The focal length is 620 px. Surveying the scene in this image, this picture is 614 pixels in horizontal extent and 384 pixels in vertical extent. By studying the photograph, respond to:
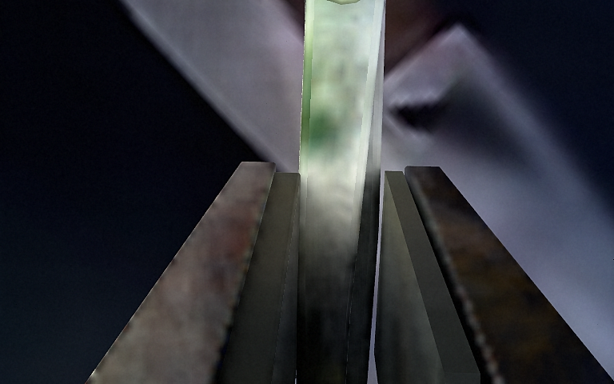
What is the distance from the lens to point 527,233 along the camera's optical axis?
16.8 cm

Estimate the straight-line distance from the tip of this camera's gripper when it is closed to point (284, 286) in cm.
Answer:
3.1

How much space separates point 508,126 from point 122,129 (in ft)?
0.349

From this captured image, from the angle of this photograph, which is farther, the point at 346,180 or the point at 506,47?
the point at 506,47

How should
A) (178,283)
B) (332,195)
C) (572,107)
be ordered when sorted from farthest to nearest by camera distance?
(572,107) → (332,195) → (178,283)

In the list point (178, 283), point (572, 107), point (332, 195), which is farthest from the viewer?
point (572, 107)

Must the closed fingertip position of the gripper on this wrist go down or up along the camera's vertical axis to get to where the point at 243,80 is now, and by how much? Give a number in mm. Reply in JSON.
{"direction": "up", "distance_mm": 39}

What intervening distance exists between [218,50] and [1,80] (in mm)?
62

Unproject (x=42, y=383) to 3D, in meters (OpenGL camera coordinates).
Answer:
(-0.072, -0.052, -0.169)

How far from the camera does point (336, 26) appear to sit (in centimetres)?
7.3

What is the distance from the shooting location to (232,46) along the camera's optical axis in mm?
173

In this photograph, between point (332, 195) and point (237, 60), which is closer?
point (332, 195)

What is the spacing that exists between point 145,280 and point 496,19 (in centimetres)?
12.0

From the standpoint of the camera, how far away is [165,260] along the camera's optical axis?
6.71 inches

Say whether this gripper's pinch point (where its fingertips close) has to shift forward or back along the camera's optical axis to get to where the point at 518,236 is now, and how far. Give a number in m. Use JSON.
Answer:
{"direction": "forward", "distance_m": 0.092}

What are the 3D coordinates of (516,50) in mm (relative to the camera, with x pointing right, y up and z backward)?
(58, 39, -171)

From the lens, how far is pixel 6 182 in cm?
17.3

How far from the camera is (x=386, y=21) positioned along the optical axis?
0.172 meters

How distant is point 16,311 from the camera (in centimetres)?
17.1

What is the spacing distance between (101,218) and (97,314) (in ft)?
0.085

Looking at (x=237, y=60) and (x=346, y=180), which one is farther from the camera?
(x=237, y=60)

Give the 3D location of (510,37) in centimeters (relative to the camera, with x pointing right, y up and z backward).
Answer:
(5.6, 4.3, -17.1)

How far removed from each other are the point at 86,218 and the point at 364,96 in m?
0.122

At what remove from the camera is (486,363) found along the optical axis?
3.6 cm

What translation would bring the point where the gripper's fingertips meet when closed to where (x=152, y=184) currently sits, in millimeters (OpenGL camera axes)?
(-46, 10, -96)

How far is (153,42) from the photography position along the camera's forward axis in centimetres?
17.4
